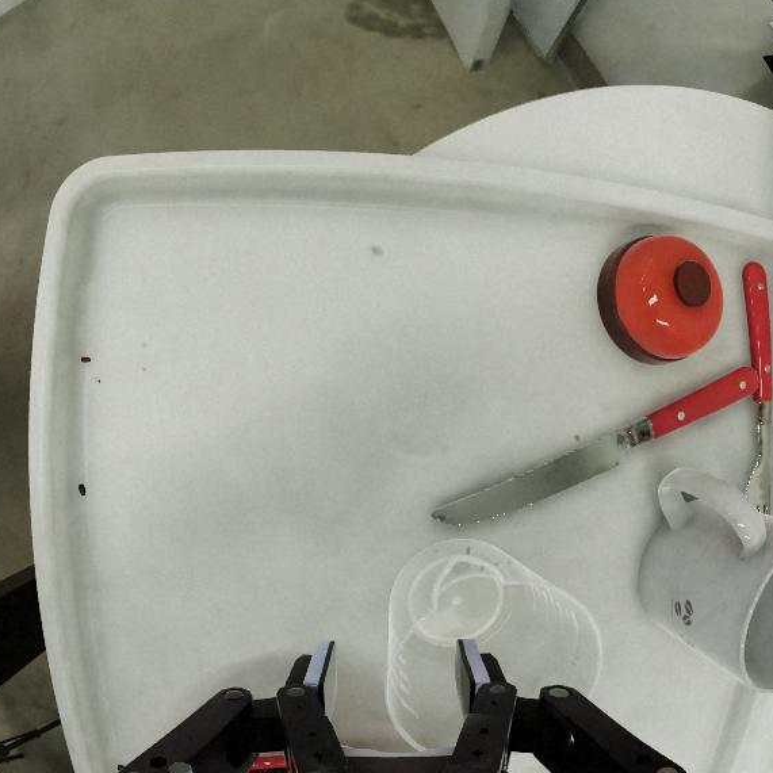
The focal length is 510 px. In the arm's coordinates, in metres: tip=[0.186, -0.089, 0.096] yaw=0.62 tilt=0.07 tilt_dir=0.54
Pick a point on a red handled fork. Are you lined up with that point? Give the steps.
Red handled fork: at (762, 364)
Spot straight below the gripper: (389, 615)
Error right in the picture ≈ 0.226 m
Error up in the picture ≈ 0.120 m
Picture right, in the arm's axes = (cos(yaw), sin(yaw)) = (cos(0.62), sin(0.62)) = (0.814, 0.581)
Picture up, in the arm's axes = (-sin(yaw), cos(yaw)) = (-0.581, 0.814)
Move = error right × picture right + error up × picture up = 0.226 × (0.814, 0.581) + 0.120 × (-0.581, 0.814) = (0.114, 0.229) m
Target = tip + move = (0.186, -0.089) + (0.114, 0.229) = (0.300, 0.140) m
Distance to move = √(0.114² + 0.229²) = 0.256 m
Lined up (within 0.02 m)? 0.256 ≥ 0.02, so no
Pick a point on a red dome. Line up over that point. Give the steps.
Red dome: at (641, 301)
Spot straight below the gripper: (389, 615)
Error right in the picture ≈ 0.121 m
Error up in the picture ≈ 0.148 m
Picture right, in the arm's axes = (cos(yaw), sin(yaw)) = (cos(0.62), sin(0.62)) = (0.814, 0.581)
Picture up, in the arm's axes = (-sin(yaw), cos(yaw)) = (-0.581, 0.814)
Move = error right × picture right + error up × picture up = 0.121 × (0.814, 0.581) + 0.148 × (-0.581, 0.814) = (0.013, 0.191) m
Target = tip + move = (0.186, -0.089) + (0.013, 0.191) = (0.199, 0.102) m
Distance to move = √(0.013² + 0.191²) = 0.191 m
Lined up before the move (within 0.02 m)? 0.191 ≥ 0.02, so no
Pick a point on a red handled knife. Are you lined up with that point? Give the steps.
Red handled knife: at (505, 497)
Spot straight below the gripper: (389, 615)
Error right in the picture ≈ 0.059 m
Error up in the picture ≈ 0.053 m
Picture right, in the arm's axes = (cos(yaw), sin(yaw)) = (cos(0.62), sin(0.62)) = (0.814, 0.581)
Picture up, in the arm's axes = (-sin(yaw), cos(yaw)) = (-0.581, 0.814)
Move = error right × picture right + error up × picture up = 0.059 × (0.814, 0.581) + 0.053 × (-0.581, 0.814) = (0.017, 0.077) m
Target = tip + move = (0.186, -0.089) + (0.017, 0.077) = (0.203, -0.012) m
Distance to move = √(0.017² + 0.077²) = 0.079 m
Lined up (within 0.02 m)? 0.079 ≥ 0.02, so no
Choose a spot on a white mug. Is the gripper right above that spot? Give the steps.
White mug: at (705, 586)
Spot straight below the gripper: (389, 615)
Error right in the picture ≈ 0.143 m
Error up in the picture ≈ 0.013 m
Picture right, in the arm's axes = (cos(yaw), sin(yaw)) = (cos(0.62), sin(0.62)) = (0.814, 0.581)
Picture up, in the arm's axes = (-sin(yaw), cos(yaw)) = (-0.581, 0.814)
Move = error right × picture right + error up × picture up = 0.143 × (0.814, 0.581) + 0.013 × (-0.581, 0.814) = (0.109, 0.094) m
Target = tip + move = (0.186, -0.089) + (0.109, 0.094) = (0.295, 0.005) m
Distance to move = √(0.109² + 0.094²) = 0.144 m
Lined up (within 0.02 m)? 0.144 ≥ 0.02, so no
